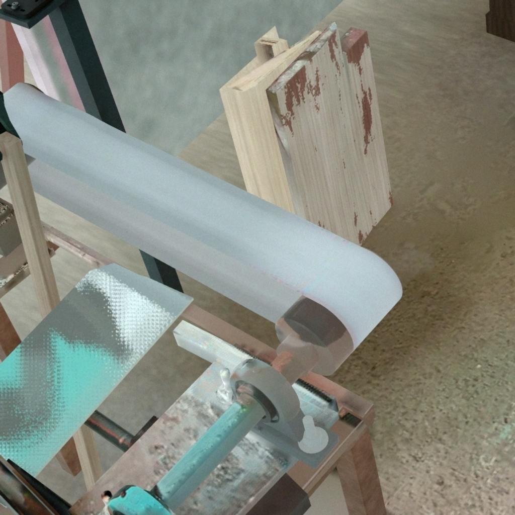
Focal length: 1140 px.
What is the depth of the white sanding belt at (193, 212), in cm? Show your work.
True size: about 14.4 cm
Edges: (168, 265), (212, 175)
Size in pixels = sqrt((212 - 168)^2 + (265 - 175)^2) = 100 px
Depth = focal length * true size / size in pixels = 1140 * 14.4 / 100 = 164.2 cm
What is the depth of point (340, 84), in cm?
229.9
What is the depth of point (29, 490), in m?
1.38
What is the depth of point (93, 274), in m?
1.65
